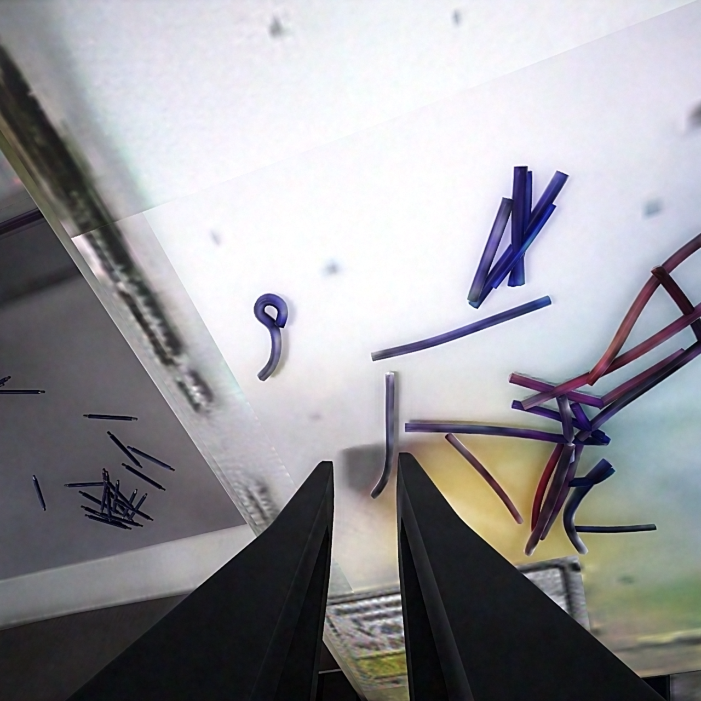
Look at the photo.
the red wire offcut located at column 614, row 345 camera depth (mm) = 95
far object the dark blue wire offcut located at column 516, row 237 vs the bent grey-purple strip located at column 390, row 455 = bent grey-purple strip
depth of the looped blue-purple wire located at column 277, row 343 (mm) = 98
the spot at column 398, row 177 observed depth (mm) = 84
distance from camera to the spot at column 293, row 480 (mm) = 122
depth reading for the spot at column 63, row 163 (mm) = 85
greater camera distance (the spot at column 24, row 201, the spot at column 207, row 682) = spot at column 24, row 201
